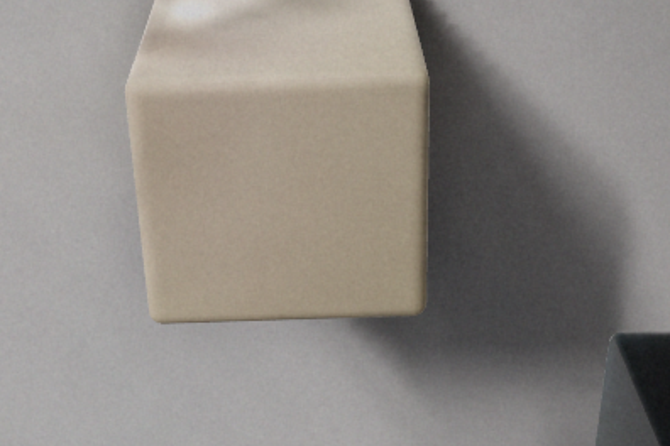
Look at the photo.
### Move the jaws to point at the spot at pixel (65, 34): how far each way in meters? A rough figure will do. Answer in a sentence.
To line the gripper up with the spot at pixel (65, 34), it should move 0.03m to the left and 0.00m up.

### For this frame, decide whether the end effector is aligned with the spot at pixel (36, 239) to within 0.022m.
nope

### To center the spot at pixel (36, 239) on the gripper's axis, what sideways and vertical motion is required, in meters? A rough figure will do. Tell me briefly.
Shift 0.03m to the left and 0.03m down.

